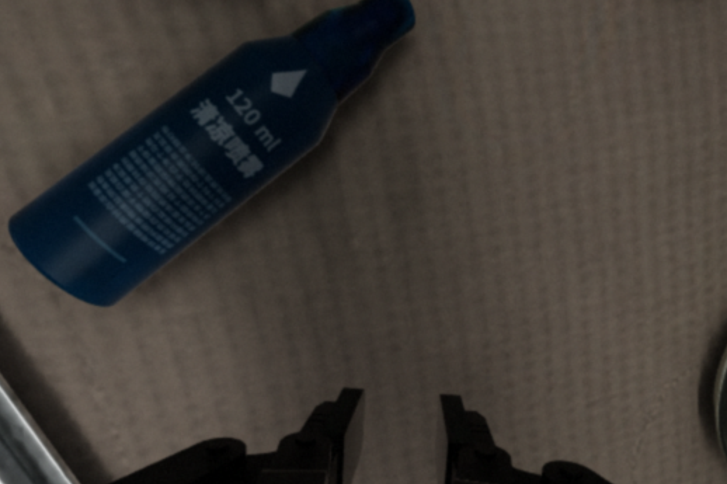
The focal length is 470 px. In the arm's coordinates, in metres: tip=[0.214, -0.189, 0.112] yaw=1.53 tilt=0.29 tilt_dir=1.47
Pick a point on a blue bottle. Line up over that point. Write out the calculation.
Blue bottle: pixel (211, 139)
Spot straight below the gripper: (358, 353)
Error right in the picture ≈ -0.059 m
Error up in the picture ≈ 0.086 m
Picture right, in the arm's axes = (cos(yaw), sin(yaw)) = (cos(1.53), sin(1.53)) = (0.041, 0.999)
Picture up, in the arm's axes = (-sin(yaw), cos(yaw)) = (-0.999, 0.041)
Move = error right · picture right + error up · picture up = -0.059 · (0.041, 0.999) + 0.086 · (-0.999, 0.041) = (-0.088, -0.055) m
Target = tip + move = (0.214, -0.189) + (-0.088, -0.055) = (0.126, -0.244) m
Length of the move = √((-0.088)² + (-0.055)²) = 0.104 m
Lined up already (within 0.02 m)? 0.104 ≥ 0.02, so no
